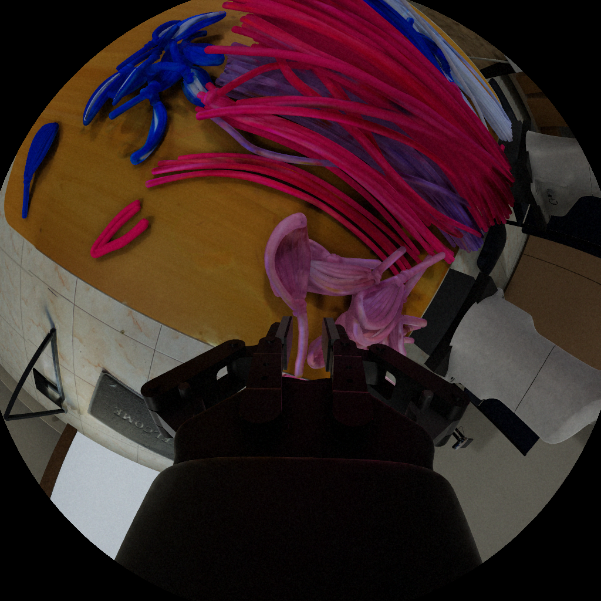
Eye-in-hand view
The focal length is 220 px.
Between the light pink petal at column 290, row 252 and the hot pink pipe cleaner at column 323, row 62, the distance is 0.137 m.
Between pixel column 348, row 229 and pixel column 361, row 193, the distance is 0.038 m.
Between the hot pink strand at column 355, row 168 and pixel column 232, row 237, the distance is 0.110 m.
Between pixel column 232, row 211 and pixel column 463, row 469, the distance is 1.907 m.
Between pixel column 449, row 378 and pixel column 199, row 257, the distance is 0.390 m.
